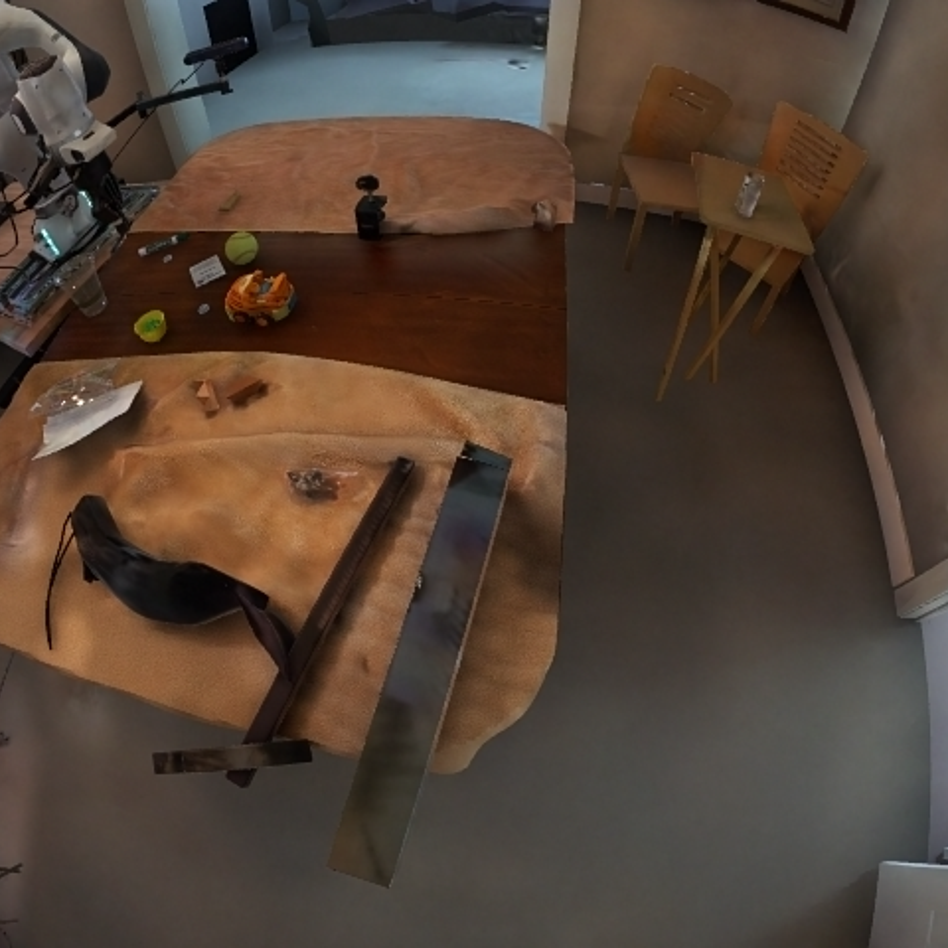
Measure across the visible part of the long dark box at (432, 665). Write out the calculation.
Real size ≈ 6.5 cm
Edge pixels: (393, 653), (457, 673)
Size in the image = √((457 − 393)² + (673 − 653)²) = 67 px
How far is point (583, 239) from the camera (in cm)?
215.4
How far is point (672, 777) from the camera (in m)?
1.14
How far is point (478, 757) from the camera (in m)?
1.17
